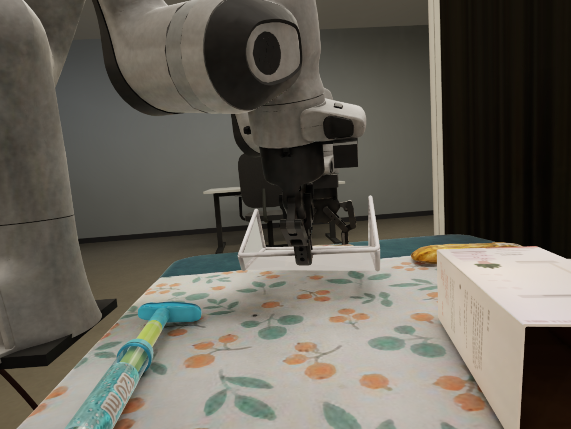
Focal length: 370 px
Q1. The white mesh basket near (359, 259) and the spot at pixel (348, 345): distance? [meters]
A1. 0.14

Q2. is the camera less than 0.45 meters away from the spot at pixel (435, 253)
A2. nope

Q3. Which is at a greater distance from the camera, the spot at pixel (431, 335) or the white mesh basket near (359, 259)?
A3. white mesh basket near (359, 259)

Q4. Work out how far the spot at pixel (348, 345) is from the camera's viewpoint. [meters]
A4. 0.38

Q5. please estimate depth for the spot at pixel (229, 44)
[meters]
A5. 0.28

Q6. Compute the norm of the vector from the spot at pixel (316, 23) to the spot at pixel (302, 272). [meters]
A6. 0.42

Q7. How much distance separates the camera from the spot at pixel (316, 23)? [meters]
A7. 0.37

